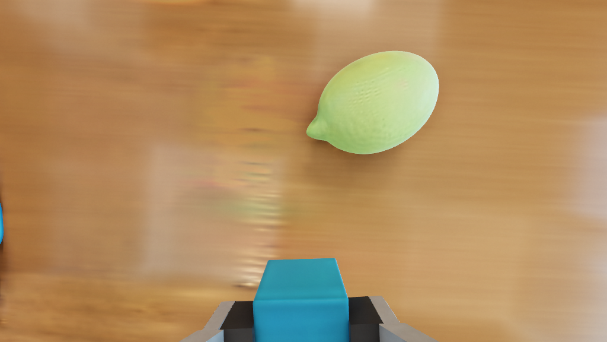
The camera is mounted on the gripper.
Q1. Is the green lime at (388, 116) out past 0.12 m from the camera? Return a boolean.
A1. False

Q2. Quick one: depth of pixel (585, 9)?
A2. 0.128 m.

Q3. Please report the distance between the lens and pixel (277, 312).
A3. 0.064 m.

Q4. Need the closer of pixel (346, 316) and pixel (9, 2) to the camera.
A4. Pixel (346, 316).

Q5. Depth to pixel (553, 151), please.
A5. 0.134 m.

